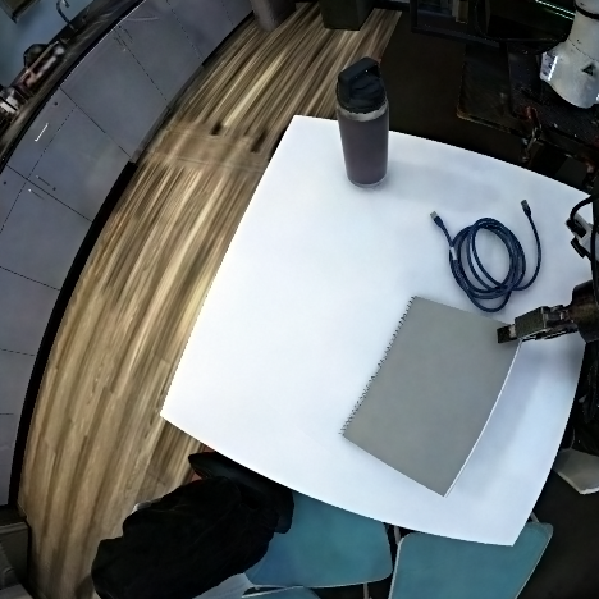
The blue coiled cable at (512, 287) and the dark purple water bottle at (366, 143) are 0.36 m apart.
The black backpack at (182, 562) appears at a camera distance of 0.44 m.
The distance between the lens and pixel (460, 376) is 0.43 m.
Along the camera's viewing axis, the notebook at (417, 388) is 0.46 m out.
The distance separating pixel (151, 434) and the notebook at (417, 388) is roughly 1.36 m.
